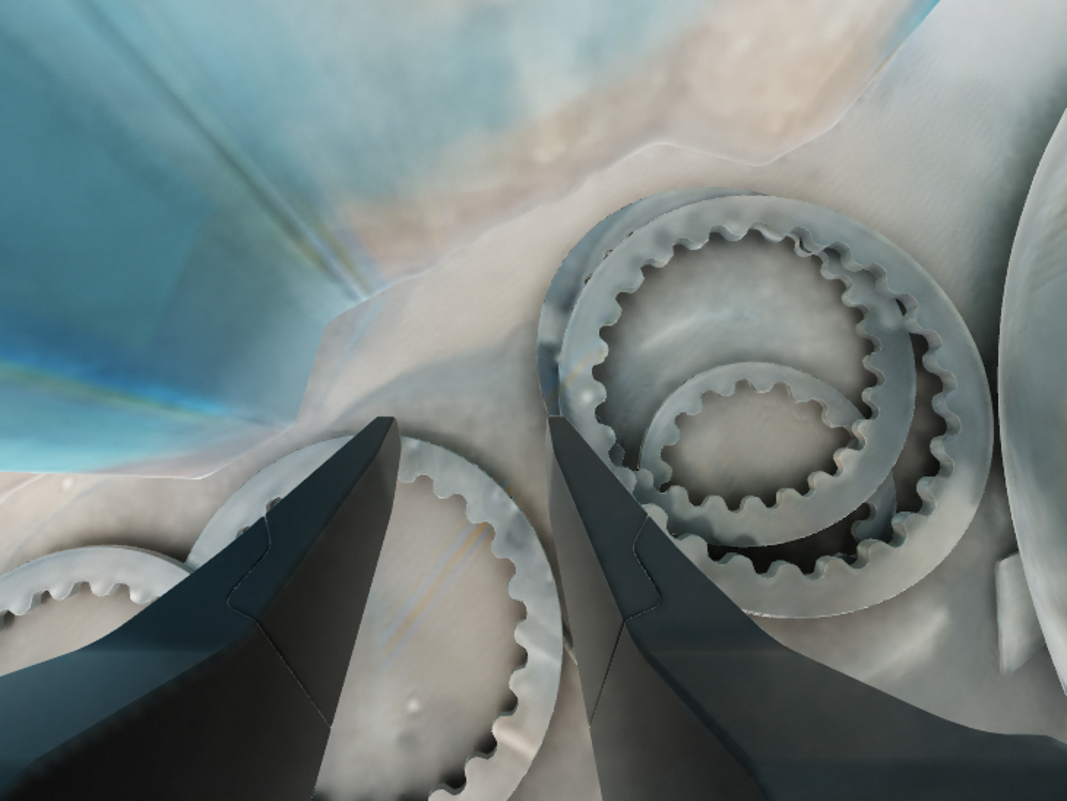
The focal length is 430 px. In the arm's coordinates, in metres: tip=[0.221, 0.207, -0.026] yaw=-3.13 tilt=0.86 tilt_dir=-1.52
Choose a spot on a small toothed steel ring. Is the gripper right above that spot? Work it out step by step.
Small toothed steel ring: pixel (668, 411)
Where the gripper would land: (486, 448)
Offset right in the picture: about 0.058 m
Offset up in the picture: about 0.011 m
Picture right, in the arm's axes = (cos(yaw), sin(yaw)) = (cos(-3.13), sin(-3.13)) = (-1.000, -0.012)
Picture up, in the arm's axes = (-sin(yaw), cos(yaw)) = (0.012, -1.000)
Move = offset right * picture right + offset up * picture up = 0.058 * (-1.000, -0.012) + 0.011 * (0.012, -1.000) = (-0.058, -0.012) m
Goal = tip + move = (0.221, 0.207) + (-0.058, -0.012) = (0.163, 0.195) m
Length of the move = sqrt((-0.058)^2 + (-0.012)^2) = 0.059 m
Lined up (within 0.02 m)? 0.059 >= 0.02, so no
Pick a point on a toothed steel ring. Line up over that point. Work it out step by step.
Toothed steel ring: pixel (896, 389)
Where the gripper would land: (486, 448)
Offset right in the picture: about 0.127 m
Offset up in the picture: about 0.018 m
Picture right, in the arm's axes = (cos(yaw), sin(yaw)) = (cos(-3.13), sin(-3.13)) = (-1.000, -0.012)
Picture up, in the arm's axes = (-sin(yaw), cos(yaw)) = (0.012, -1.000)
Move = offset right * picture right + offset up * picture up = 0.127 * (-1.000, -0.012) + 0.018 * (0.012, -1.000) = (-0.127, -0.020) m
Goal = tip + move = (0.221, 0.207) + (-0.127, -0.020) = (0.094, 0.187) m
Length of the move = sqrt((-0.127)^2 + (-0.020)^2) = 0.129 m
Already lined up (within 0.02 m)? 0.129 >= 0.02, so no
